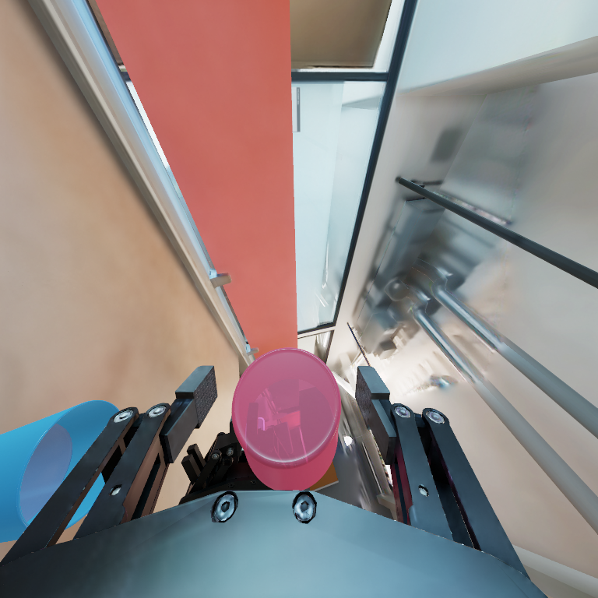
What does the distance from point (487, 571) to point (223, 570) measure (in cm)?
4.3

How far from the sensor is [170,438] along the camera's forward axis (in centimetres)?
6.0

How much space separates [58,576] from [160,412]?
0.036 meters

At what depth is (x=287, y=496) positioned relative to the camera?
0.039 m

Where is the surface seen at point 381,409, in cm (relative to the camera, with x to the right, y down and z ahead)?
(3.1, 4.1, 6.8)

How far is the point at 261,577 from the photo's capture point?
1.14 inches

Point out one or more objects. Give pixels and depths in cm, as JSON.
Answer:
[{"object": "magenta plastic cup", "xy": [293, 415], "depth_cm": 8.9}]

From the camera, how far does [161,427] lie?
0.060 metres

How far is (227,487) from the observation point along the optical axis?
135mm

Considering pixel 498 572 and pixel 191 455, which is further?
pixel 191 455

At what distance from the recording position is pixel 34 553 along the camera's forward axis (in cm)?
3.1

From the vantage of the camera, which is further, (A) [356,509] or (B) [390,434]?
(B) [390,434]

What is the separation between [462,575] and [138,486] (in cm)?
6.9

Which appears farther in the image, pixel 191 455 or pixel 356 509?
pixel 191 455

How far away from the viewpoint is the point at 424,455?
50 millimetres

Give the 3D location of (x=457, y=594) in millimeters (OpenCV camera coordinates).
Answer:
(24, 45, 28)

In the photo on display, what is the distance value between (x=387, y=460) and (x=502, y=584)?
33mm

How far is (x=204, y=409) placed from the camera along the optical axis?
8.1 centimetres
